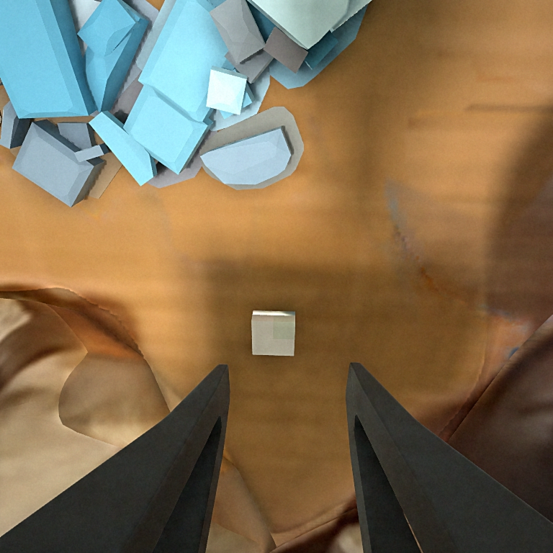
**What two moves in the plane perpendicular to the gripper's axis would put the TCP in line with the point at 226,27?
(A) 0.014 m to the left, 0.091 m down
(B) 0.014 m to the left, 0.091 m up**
B

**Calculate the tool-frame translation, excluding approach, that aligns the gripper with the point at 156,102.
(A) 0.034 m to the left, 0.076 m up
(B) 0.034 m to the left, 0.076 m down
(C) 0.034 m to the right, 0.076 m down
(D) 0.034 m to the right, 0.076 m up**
A

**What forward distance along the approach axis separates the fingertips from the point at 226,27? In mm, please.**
6 mm.

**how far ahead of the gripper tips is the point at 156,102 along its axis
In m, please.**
0.014 m.

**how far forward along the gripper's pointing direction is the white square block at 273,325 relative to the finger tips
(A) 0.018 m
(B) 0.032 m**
A

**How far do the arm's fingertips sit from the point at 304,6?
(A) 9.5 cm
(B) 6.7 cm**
A

